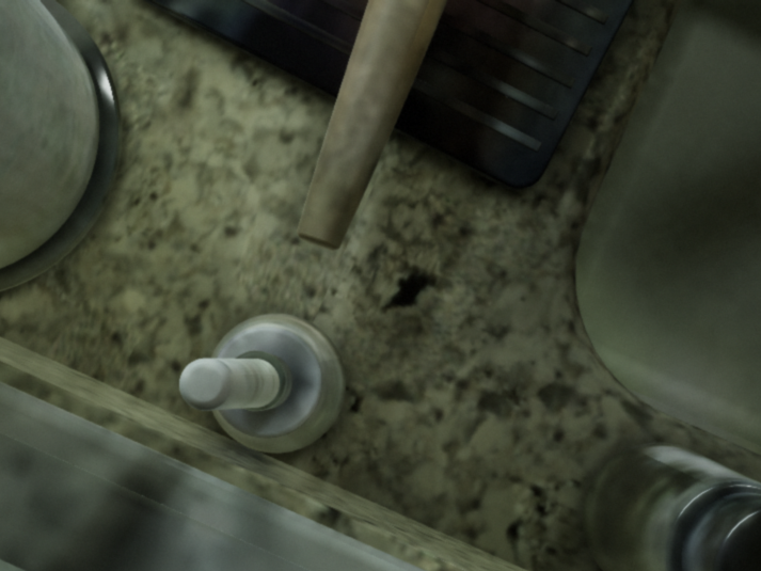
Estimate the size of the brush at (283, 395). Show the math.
Physical span ≈ 7.4 cm
Edges: (224, 336), (323, 435)
Span in pixels = √((323 - 224)² + (435 - 336)²) = 140 px
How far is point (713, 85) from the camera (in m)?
0.861
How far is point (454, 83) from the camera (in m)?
0.615
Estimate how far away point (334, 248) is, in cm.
58.4
